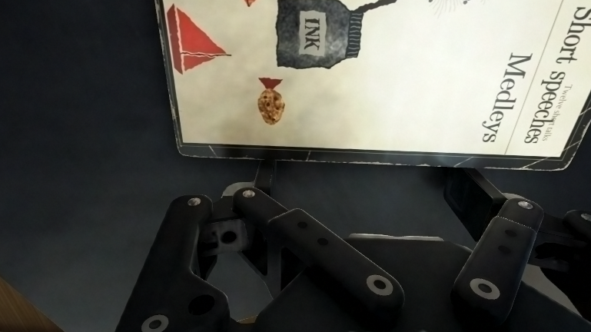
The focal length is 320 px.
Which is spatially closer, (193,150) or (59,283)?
(193,150)

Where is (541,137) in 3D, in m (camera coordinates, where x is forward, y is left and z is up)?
(0.137, -0.105, 0.012)

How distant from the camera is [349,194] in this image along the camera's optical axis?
0.562 feet

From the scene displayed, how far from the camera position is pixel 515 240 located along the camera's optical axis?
0.089 m

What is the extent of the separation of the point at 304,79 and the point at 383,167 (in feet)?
0.215

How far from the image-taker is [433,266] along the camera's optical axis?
3.48 inches

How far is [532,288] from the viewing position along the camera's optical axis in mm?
84

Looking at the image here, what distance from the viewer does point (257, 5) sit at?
0.380ft

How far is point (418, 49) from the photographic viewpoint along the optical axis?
0.399 ft

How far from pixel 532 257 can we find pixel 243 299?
0.163 metres

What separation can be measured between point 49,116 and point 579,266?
0.758 feet

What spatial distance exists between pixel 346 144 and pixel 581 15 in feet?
0.313

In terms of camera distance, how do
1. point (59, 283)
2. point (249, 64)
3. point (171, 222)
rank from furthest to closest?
point (59, 283)
point (249, 64)
point (171, 222)

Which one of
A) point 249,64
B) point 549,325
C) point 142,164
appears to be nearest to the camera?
point 549,325

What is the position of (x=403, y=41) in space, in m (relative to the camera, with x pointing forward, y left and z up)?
(0.120, -0.040, 0.047)

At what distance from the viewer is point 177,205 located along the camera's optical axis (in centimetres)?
10.7

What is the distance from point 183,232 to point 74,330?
0.209m

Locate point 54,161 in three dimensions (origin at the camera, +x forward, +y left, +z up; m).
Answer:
(0.165, 0.126, 0.002)

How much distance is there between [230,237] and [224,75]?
6.3 cm

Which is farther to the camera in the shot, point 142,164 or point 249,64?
point 142,164

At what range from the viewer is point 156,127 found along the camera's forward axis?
156 millimetres

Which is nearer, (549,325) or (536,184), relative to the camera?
(549,325)

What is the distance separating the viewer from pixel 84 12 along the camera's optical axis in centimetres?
13.3
